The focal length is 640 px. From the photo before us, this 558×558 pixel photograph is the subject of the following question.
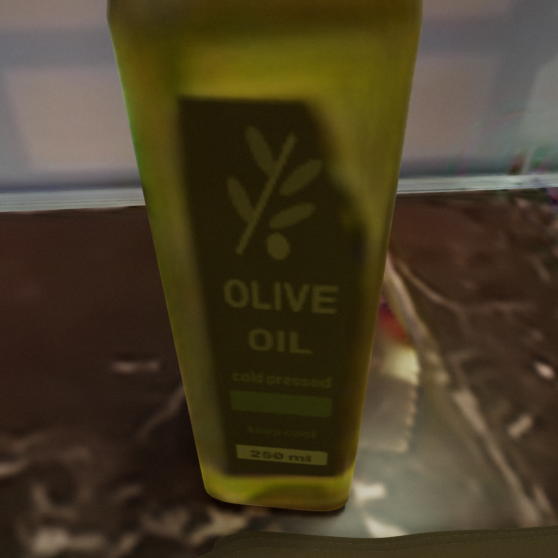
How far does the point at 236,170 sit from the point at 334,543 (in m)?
0.114

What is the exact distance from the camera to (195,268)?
11.0cm

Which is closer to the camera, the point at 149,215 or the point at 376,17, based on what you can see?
the point at 376,17

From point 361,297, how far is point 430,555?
85 mm

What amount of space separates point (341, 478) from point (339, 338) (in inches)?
2.32

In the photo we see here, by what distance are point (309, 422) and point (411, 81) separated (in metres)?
0.083

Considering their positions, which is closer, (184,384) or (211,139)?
(211,139)

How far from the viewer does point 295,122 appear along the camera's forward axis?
8.6 cm

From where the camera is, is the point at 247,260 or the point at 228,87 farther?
the point at 247,260

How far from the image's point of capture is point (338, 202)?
96mm

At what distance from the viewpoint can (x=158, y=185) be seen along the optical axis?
0.098m

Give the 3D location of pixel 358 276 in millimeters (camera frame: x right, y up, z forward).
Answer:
(13, 1, 108)

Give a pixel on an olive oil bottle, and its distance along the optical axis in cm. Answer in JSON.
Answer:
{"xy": [286, 101], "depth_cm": 8.4}

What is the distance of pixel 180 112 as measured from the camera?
8.7cm

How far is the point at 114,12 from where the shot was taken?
0.080 m

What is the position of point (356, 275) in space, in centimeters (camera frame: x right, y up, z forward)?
(1.3, 0.1, 10.7)

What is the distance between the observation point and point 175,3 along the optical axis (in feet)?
0.251

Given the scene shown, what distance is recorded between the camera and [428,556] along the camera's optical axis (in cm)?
16.0
